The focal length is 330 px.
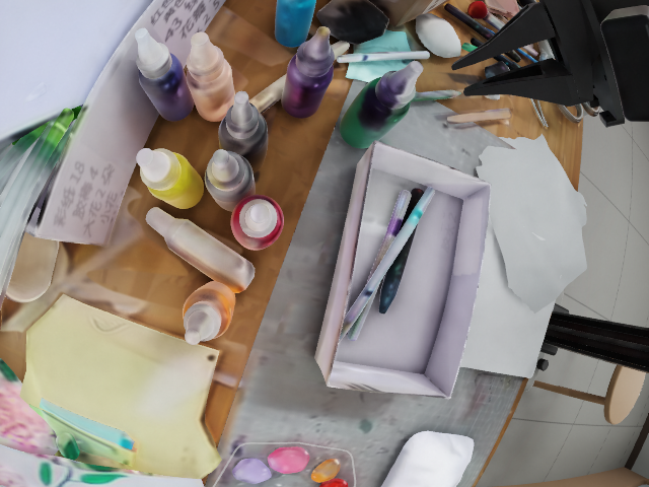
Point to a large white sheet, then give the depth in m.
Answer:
(530, 273), 0.296 m

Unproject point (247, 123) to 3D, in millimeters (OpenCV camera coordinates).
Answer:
(-43, -67, 172)

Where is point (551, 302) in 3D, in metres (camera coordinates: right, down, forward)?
(0.258, 0.067, 0.311)

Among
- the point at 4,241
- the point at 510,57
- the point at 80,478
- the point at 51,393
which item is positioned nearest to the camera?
the point at 4,241

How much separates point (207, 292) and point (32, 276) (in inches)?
7.37

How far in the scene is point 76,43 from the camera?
0.431 feet

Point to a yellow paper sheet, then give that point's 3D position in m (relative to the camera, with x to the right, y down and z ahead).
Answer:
(175, 374), at (-0.122, 0.108, 0.238)

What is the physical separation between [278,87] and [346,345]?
219 mm

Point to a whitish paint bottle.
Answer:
(232, 263)

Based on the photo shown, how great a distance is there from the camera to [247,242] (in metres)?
0.190

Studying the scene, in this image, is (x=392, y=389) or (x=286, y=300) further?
(x=286, y=300)

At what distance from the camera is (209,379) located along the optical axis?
24.4 cm

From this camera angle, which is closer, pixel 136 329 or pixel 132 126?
pixel 132 126

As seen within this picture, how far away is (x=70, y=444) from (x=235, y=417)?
6.78 inches

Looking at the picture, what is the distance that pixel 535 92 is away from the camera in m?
0.156

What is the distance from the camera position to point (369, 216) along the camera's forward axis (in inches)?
10.53

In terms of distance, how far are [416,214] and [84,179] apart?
246mm

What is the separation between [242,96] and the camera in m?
0.149

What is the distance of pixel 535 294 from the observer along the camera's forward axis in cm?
30.2

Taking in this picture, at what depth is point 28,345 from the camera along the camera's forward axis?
0.206 meters
